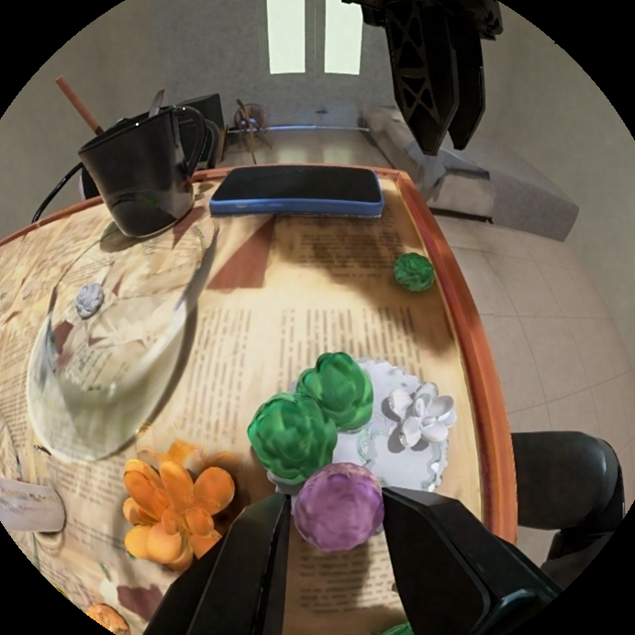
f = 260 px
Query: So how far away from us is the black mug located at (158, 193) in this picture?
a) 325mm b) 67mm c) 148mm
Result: c
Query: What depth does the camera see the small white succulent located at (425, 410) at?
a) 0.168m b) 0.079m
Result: b
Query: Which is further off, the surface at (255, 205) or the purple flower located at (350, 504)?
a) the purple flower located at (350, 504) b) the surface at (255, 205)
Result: b
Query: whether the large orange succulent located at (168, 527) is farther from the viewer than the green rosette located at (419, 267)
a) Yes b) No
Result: b
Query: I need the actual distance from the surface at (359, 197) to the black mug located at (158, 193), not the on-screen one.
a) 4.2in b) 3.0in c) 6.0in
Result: c
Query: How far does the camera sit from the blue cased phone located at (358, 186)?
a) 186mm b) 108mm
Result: a
